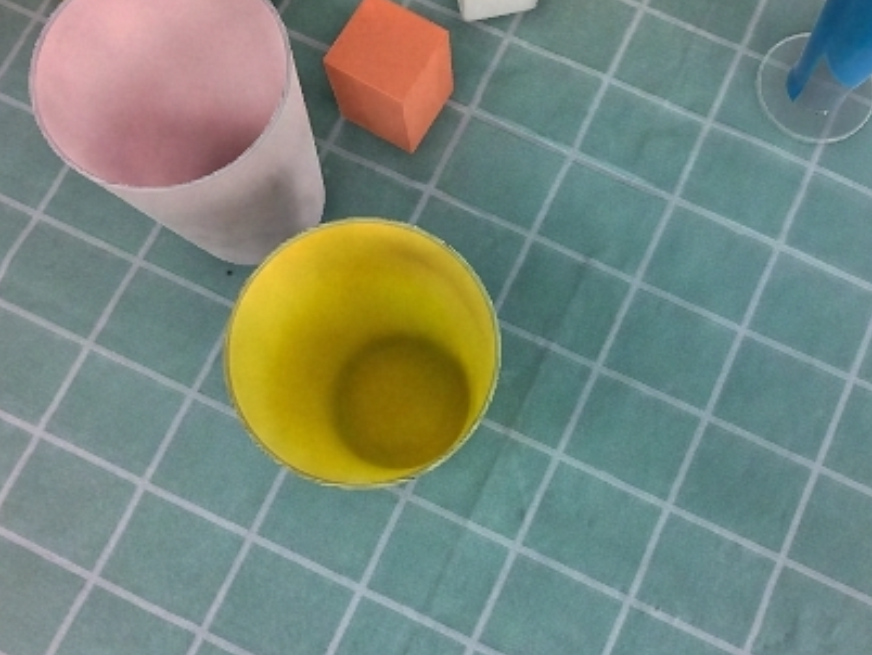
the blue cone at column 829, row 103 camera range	278mm
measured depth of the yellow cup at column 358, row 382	263mm
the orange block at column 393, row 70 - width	51mm
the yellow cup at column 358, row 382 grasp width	77mm
